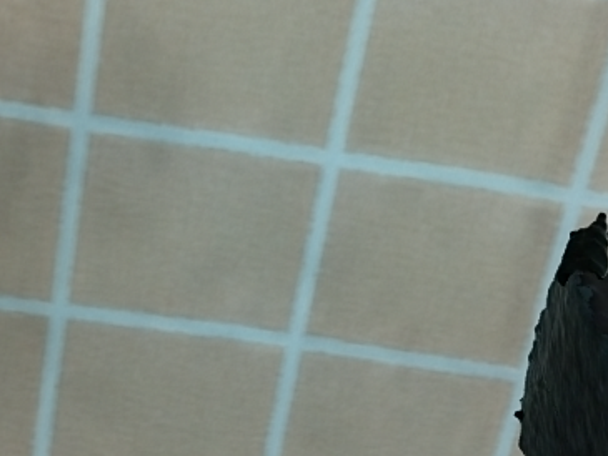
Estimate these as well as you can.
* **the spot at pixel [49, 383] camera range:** 21.0 cm.
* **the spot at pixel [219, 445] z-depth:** 21.8 cm.
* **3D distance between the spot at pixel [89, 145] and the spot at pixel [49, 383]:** 5.2 cm.
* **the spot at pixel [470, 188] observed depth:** 20.2 cm.
